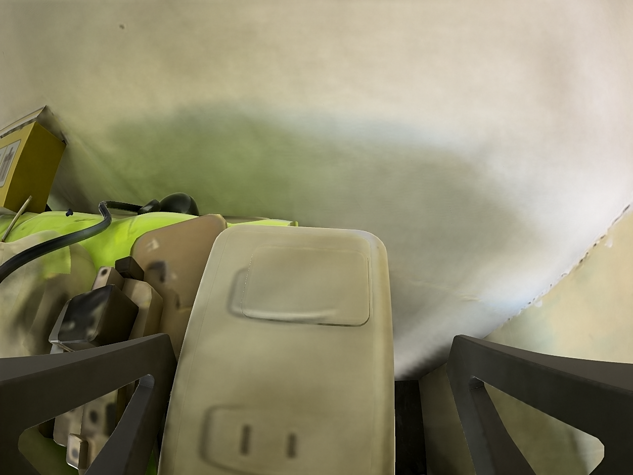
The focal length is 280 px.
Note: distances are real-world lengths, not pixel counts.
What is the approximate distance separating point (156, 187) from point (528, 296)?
2.070 feet

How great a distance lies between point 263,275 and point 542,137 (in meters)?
0.265

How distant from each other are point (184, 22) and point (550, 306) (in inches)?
25.32

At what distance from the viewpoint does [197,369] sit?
0.222ft

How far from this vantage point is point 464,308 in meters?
0.456

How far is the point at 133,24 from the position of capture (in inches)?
5.17

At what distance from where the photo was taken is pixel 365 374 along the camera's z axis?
0.068 meters

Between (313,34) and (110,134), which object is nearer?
(313,34)

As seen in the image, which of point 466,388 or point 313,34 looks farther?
point 313,34

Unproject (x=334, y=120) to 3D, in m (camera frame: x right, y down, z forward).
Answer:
(0.014, -0.091, 0.202)

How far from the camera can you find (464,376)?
66 millimetres

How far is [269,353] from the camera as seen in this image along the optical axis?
72 millimetres

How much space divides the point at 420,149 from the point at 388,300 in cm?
17.4

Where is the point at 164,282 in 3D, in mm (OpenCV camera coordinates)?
(-69, 20, 113)

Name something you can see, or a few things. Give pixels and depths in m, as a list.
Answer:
- black cord [170, 203]: 0.209 m

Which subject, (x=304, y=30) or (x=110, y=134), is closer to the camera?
(x=304, y=30)

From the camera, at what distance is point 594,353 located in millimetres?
250

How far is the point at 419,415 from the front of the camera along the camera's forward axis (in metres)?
0.943
